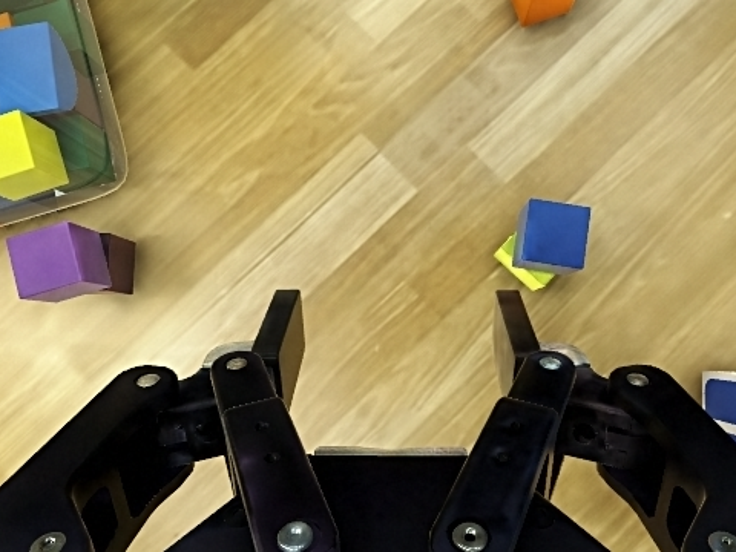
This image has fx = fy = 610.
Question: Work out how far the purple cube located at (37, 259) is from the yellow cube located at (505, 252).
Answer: The segment joining the purple cube located at (37, 259) and the yellow cube located at (505, 252) has a length of 19.1 cm.

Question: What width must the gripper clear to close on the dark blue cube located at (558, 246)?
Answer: The dark blue cube located at (558, 246) is roughly 2.9 cm across.

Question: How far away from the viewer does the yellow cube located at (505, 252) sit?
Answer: From the viewpoint of this photo, the yellow cube located at (505, 252) is 26.8 cm away.

